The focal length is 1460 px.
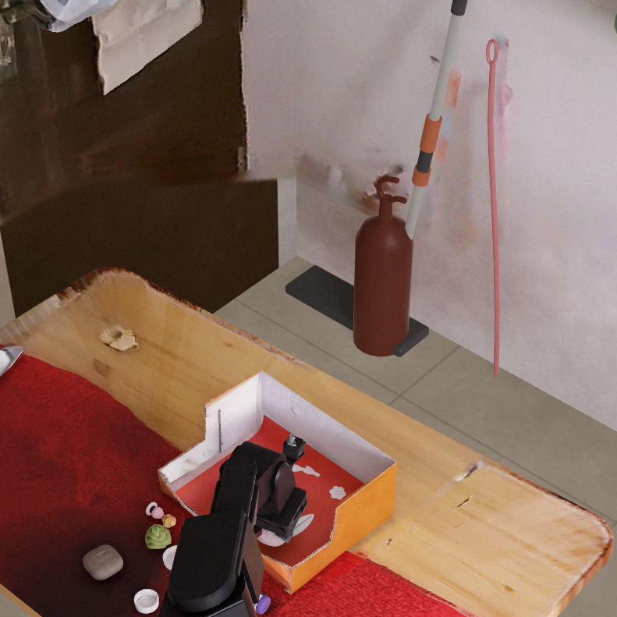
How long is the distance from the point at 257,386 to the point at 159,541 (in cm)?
29.9

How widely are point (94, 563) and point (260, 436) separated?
0.358 meters

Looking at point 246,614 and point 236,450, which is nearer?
point 246,614

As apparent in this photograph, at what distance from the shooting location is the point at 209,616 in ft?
5.522

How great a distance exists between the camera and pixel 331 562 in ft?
7.009

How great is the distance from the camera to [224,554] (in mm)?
1741

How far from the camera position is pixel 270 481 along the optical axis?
6.517 ft

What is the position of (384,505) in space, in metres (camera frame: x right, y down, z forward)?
(0.113, 0.293, 2.168)

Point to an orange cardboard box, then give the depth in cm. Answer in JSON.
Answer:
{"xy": [356, 520], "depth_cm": 212.8}

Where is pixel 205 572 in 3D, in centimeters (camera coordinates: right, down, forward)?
(-12.2, 31.2, 172.0)

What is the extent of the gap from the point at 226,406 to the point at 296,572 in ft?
1.029

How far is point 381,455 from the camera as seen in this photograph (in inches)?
84.61

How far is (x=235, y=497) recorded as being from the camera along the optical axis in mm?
1885

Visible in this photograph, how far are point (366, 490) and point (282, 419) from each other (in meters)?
0.248

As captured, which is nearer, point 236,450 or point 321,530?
point 236,450

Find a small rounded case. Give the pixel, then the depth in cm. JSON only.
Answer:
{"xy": [108, 557], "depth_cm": 211.5}

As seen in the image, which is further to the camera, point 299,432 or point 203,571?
point 299,432

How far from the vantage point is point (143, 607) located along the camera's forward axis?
2073 millimetres

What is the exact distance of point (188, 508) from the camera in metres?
2.169
